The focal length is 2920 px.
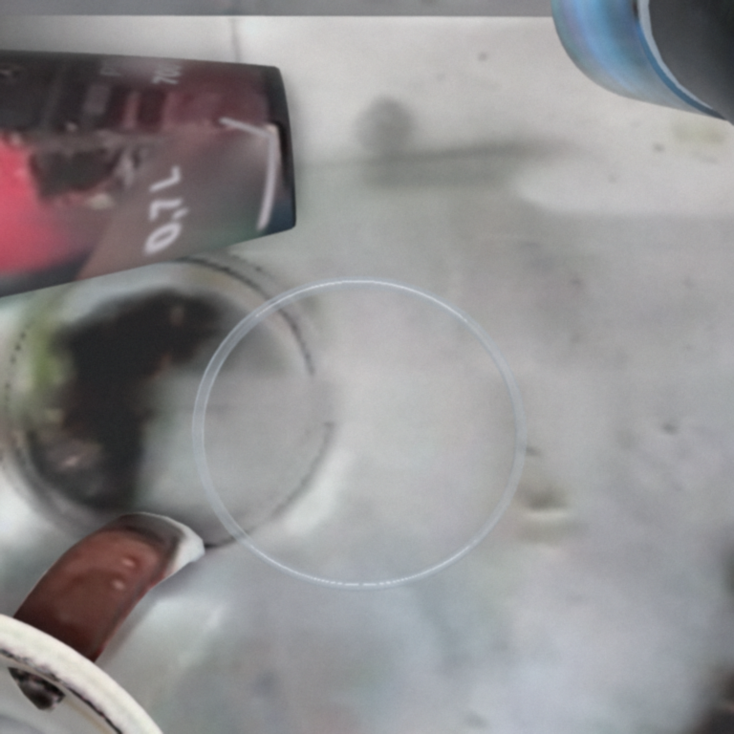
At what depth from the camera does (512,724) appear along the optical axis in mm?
679

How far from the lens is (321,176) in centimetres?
72.9

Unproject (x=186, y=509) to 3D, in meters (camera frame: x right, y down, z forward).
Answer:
(-0.043, 0.034, 0.696)

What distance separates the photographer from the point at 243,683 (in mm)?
681

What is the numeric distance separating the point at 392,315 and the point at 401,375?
0.052 ft

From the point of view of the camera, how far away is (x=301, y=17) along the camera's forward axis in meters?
0.745

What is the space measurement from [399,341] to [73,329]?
0.080m

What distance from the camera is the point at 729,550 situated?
2.281 feet

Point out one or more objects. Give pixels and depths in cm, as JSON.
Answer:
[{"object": "clear glass", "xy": [242, 537], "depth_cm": 69.1}, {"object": "cream saucepan", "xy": [61, 631], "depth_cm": 62.9}]

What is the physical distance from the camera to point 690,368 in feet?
2.337

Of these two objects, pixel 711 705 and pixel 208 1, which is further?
pixel 208 1

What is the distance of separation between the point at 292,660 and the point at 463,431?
70mm

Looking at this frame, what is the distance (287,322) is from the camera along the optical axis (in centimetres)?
71.4

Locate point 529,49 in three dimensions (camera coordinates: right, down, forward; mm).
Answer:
(41, -81, 743)

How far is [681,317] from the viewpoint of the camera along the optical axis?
717 mm

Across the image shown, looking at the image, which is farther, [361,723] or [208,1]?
[208,1]

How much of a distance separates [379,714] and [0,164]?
0.529ft
